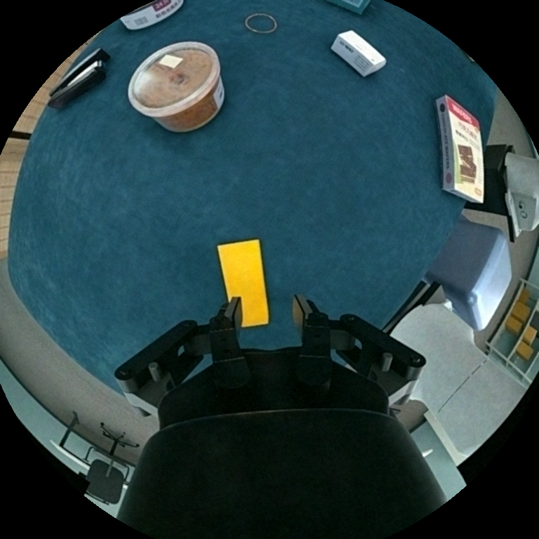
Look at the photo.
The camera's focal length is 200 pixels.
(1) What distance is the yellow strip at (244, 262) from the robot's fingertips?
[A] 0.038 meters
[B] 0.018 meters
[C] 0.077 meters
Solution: C
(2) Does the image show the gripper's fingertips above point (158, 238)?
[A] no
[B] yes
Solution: A
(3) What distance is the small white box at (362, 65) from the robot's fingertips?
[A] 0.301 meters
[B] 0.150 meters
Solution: A
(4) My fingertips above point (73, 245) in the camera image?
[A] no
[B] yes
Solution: A
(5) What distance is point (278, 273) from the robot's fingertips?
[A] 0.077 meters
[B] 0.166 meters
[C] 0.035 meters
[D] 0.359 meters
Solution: A
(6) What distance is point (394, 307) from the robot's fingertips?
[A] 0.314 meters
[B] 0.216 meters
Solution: B
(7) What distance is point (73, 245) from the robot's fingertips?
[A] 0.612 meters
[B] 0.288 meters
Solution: B
